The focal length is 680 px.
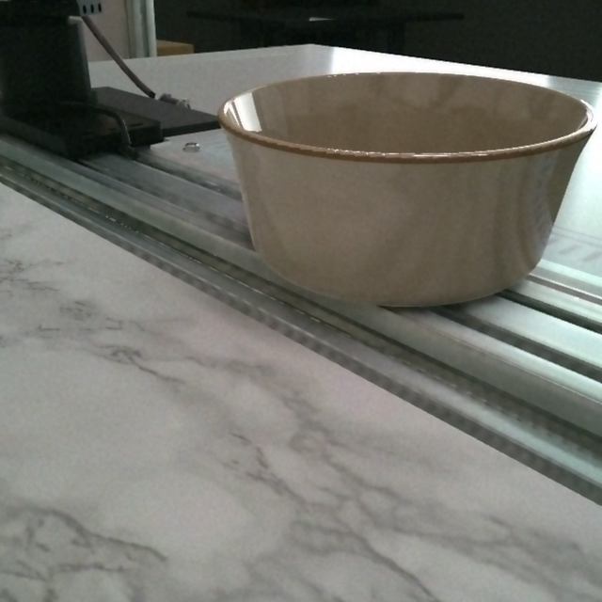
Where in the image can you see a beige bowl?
(448, 157)

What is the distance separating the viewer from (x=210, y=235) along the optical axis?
31.7 centimetres

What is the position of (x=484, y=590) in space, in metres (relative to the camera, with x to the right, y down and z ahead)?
(0.037, 0.058, 0.137)

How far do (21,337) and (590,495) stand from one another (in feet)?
0.60

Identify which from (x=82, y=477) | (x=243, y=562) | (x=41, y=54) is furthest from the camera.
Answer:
(x=41, y=54)

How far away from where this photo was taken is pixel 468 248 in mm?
231

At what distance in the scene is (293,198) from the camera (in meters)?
0.23

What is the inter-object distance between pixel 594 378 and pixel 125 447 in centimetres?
14.8

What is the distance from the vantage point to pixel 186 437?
0.18 meters

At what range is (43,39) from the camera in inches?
17.77

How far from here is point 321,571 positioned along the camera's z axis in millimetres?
141

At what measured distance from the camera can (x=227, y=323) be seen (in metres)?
0.24

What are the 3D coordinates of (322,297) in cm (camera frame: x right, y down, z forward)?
(0.8, -0.1, 27.2)

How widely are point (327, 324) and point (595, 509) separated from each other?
0.14 m

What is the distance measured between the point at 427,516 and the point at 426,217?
0.334 feet

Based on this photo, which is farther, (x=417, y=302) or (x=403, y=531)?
(x=417, y=302)

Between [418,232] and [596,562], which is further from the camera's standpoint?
[418,232]

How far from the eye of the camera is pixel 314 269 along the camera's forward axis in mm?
247
